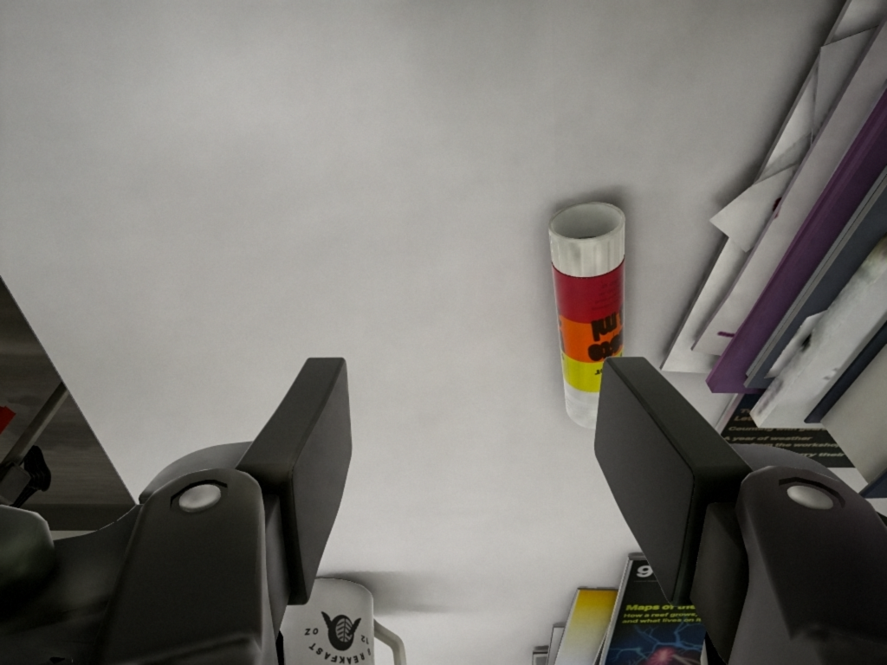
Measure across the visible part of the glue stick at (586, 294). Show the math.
True size ≈ 8.8 cm
Endpoints: (586, 202), (586, 391)
Size in pixels = 391 − 202 = 189 px
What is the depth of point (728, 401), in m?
0.29
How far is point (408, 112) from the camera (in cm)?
18.4
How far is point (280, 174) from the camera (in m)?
0.20
